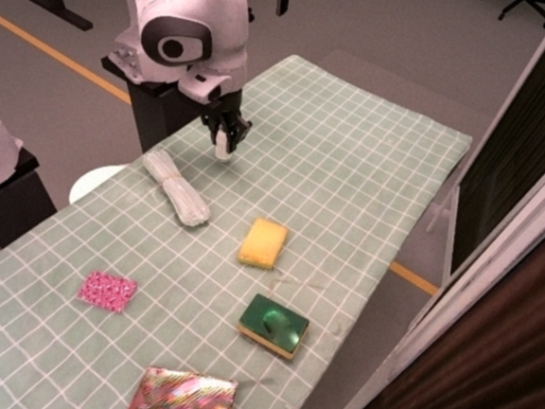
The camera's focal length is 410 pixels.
**Question:** For this image, determine the depth of the pink mottled card located at x=98, y=293.
**Answer:** About 71.8 cm

**Question:** How far off is the yellow sponge located at x=251, y=253 from whoever took this picture?
**Answer:** About 77.2 cm

**Question:** Along the viewing direction, how far away is pixel x=178, y=52?
**Answer:** About 65.4 cm

**Question:** I want to know how far pixel x=361, y=289 is from the pink mottled card located at x=98, y=293.
**Answer:** About 47.1 cm

**Question:** Answer this for the image: pixel x=67, y=303 closer to the camera than pixel x=375, y=183? (yes/no)
**Answer:** Yes

**Question:** Compute the depth of pixel x=465, y=394 in camera coordinates.
**Answer:** About 47.0 cm

**Question:** So how far away from us is pixel x=475, y=211 in this picture?
**Answer:** About 128.4 cm

**Question:** What depth would a depth sensor at the camera report for pixel x=361, y=289?
**Answer:** About 75.9 cm

